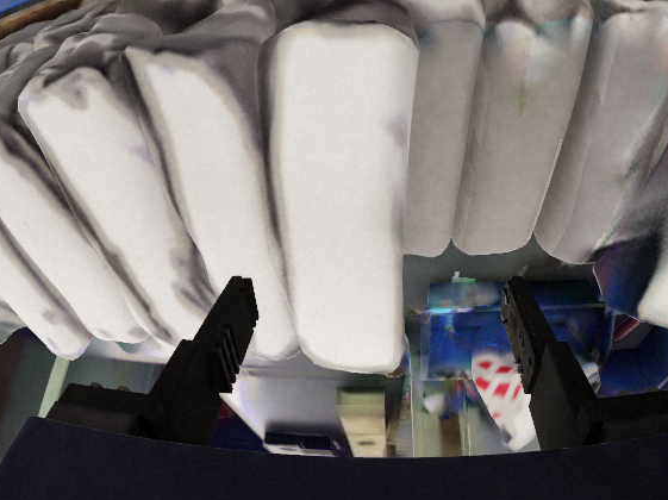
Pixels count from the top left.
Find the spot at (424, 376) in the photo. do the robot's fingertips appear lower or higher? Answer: higher
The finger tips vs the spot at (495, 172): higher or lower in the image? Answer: lower
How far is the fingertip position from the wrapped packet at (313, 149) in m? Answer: 0.058
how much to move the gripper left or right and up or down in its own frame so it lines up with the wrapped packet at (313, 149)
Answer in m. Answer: 0.023 to the left, then 0.039 up
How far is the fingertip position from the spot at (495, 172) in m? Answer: 0.140
